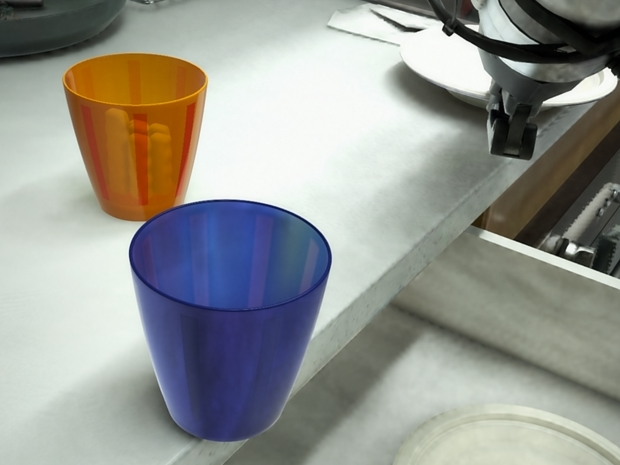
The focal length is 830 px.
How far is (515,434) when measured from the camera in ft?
1.87

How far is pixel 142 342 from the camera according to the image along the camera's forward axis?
0.39 m

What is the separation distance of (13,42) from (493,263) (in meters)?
0.42

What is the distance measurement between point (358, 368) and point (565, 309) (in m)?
0.16

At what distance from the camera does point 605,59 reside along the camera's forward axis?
0.42 metres

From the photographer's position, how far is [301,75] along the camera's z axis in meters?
0.70

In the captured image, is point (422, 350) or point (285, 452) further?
point (422, 350)

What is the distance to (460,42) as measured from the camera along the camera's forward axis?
29.44 inches

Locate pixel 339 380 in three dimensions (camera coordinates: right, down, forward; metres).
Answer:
(0.022, 0.111, 0.617)

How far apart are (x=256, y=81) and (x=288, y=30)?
0.14 metres

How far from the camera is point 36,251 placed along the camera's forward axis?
451 millimetres

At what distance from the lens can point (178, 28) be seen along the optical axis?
78.4 cm

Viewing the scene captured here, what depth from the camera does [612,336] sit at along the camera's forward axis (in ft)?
1.96

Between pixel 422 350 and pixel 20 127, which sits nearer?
pixel 20 127

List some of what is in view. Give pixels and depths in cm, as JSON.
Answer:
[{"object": "dark blue plastic cup", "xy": [210, 276], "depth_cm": 36.4}, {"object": "folded cloth", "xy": [359, 22], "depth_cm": 83.0}, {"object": "orange plastic cup", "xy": [146, 97], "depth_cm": 50.5}]

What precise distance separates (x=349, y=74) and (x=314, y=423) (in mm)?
303

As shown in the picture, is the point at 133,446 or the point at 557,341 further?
the point at 557,341

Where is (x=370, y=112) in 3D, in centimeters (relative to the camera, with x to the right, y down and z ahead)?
(4.7, -9.3, 64.5)
